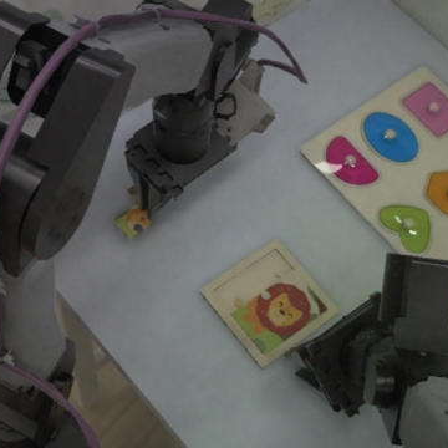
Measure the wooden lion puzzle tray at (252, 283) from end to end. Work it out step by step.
Actual size ~ 10.9 cm
Edge pixels: (239, 263), (300, 340)
Size in the image = sqrt((300 - 239)**2 + (340 - 263)**2) = 98 px
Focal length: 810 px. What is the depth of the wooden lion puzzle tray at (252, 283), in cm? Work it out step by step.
Distance = focal length * actual size / size in the image = 810 * 10.9 / 98 = 90.1 cm
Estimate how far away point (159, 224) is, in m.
0.91
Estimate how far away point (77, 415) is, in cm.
63.5
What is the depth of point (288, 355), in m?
0.82
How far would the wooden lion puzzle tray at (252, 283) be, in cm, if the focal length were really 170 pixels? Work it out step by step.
Distance = focal length * actual size / size in the image = 170 * 10.9 / 98 = 18.9 cm
